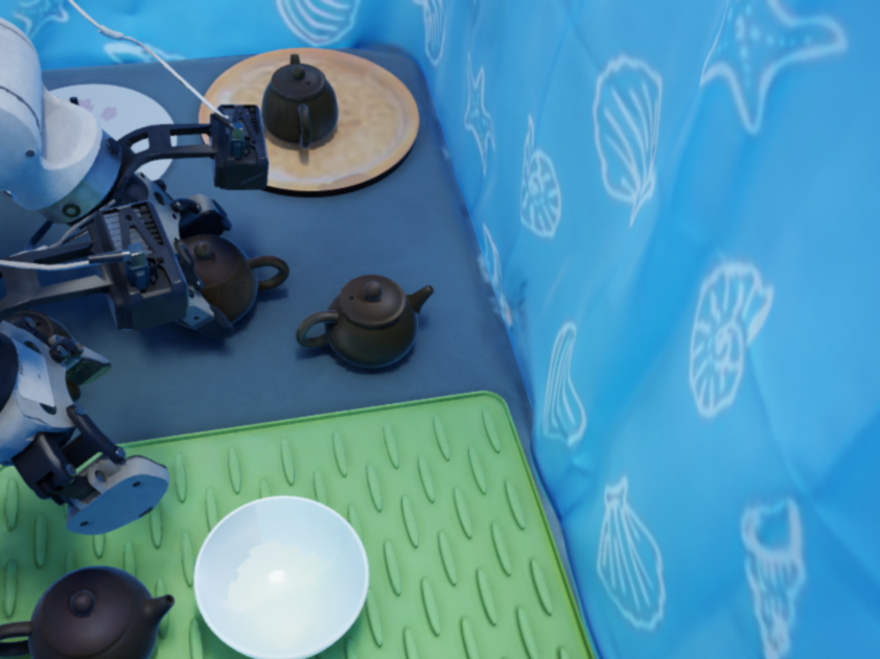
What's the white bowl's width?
approx. 0.111 meters
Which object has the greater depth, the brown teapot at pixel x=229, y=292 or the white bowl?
the brown teapot
